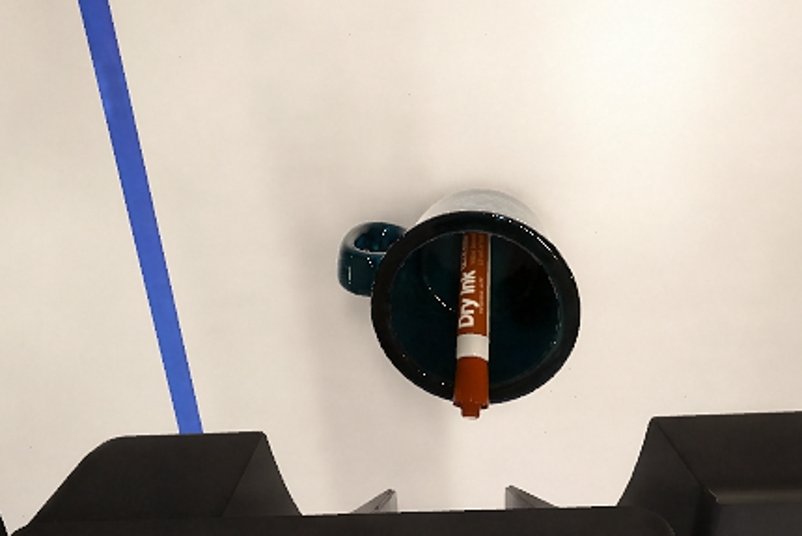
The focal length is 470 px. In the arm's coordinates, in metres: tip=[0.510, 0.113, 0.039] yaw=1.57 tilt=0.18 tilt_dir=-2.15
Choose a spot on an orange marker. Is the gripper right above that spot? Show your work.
Orange marker: pixel (472, 329)
Spot straight below the gripper: (469, 349)
Offset right in the picture ≈ 0.001 m
Offset up in the picture ≈ 0.007 m
Picture right, in the arm's axes = (cos(yaw), sin(yaw)) = (cos(1.57), sin(1.57)) = (0.001, 1.000)
Picture up, in the arm's axes = (-sin(yaw), cos(yaw)) = (-1.000, 0.001)
Move = offset right * picture right + offset up * picture up = 0.001 * (0.001, 1.000) + 0.007 * (-1.000, 0.001) = (-0.007, 0.001) m
New position = tip + move = (0.510, 0.113) + (-0.007, 0.001) = (0.503, 0.114) m
Distance to move = sqrt((-0.007)^2 + 0.001^2) = 0.007 m
Lined up (within 0.02 m)? 0.007 < 0.02, so yes
